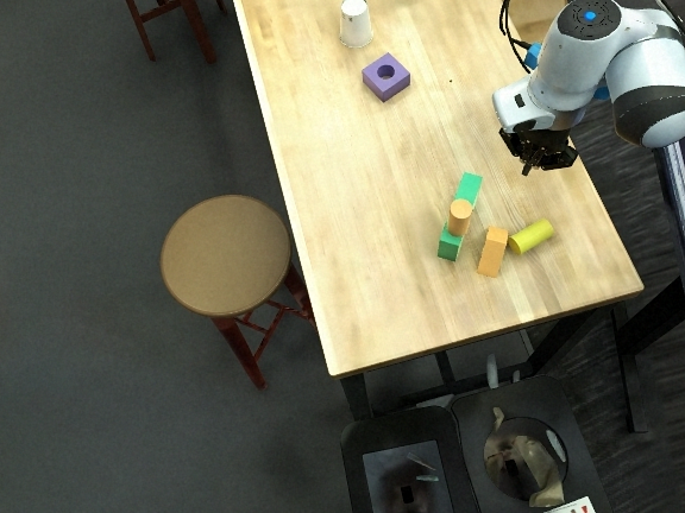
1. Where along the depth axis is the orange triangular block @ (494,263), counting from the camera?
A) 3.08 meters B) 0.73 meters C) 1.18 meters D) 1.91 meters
C
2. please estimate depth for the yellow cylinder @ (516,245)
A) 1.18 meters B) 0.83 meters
A
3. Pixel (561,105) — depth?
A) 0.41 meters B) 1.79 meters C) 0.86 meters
C
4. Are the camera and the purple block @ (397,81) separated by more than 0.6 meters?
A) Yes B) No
A
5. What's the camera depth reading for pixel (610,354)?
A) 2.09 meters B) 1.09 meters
A
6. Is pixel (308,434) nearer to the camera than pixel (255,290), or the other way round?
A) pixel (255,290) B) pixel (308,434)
A
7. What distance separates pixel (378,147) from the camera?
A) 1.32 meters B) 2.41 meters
A
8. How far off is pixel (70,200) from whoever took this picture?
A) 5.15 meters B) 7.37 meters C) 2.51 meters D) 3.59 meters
C
